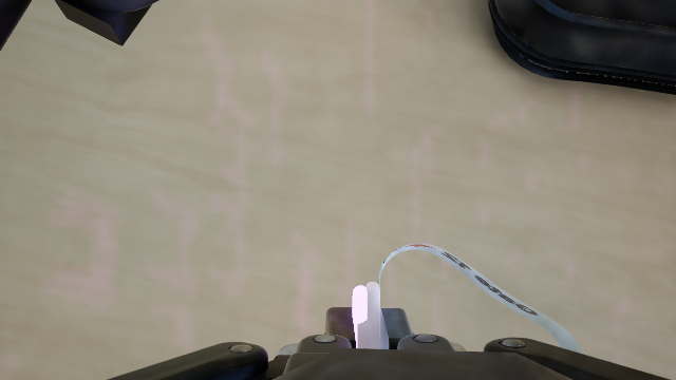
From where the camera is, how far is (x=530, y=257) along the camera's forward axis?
0.979ft

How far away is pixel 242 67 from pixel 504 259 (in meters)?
0.153

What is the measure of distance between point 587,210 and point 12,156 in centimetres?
27.0

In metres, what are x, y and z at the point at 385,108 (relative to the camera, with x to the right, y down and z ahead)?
(0.022, -0.039, 0.318)

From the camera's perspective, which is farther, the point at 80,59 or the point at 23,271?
the point at 80,59

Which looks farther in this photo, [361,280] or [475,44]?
[475,44]

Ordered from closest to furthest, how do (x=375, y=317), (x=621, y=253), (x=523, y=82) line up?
(x=375, y=317), (x=621, y=253), (x=523, y=82)

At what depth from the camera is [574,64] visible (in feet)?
0.946

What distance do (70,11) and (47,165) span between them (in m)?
0.208

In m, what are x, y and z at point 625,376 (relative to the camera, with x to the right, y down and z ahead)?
(0.054, 0.035, 0.125)

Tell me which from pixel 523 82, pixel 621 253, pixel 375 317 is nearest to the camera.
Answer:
pixel 375 317

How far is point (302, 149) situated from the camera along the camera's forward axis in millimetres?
315

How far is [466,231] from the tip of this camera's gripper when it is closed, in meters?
0.120

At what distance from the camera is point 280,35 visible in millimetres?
329

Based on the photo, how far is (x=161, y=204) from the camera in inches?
12.31

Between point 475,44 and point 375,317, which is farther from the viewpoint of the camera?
point 475,44

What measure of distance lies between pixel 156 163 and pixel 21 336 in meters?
0.098

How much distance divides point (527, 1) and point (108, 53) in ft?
0.655

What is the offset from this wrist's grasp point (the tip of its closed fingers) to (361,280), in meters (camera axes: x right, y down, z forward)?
(0.002, -0.005, 0.103)

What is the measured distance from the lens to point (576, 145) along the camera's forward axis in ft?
1.014

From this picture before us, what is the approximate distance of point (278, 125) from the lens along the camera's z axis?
1.046 ft

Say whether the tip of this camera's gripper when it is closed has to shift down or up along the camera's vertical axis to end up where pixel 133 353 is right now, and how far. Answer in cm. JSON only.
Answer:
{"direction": "down", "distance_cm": 2.7}

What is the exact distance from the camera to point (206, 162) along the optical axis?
316mm

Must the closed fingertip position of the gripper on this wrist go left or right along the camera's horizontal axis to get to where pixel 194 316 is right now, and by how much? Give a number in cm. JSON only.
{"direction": "left", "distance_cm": 7.2}

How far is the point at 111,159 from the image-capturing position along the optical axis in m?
0.319

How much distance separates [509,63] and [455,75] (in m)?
0.026

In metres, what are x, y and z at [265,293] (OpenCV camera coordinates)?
(-0.032, 0.047, 0.301)
